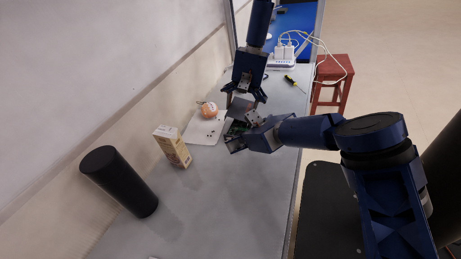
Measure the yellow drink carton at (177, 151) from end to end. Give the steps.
Actual size ≈ 14.2 cm
Opposite edges: (160, 124), (187, 167)
Apparent size = √((187 − 160)² + (167 − 124)²) = 51 px
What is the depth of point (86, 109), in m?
0.400
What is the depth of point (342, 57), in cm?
139.0
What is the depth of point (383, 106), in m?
1.595
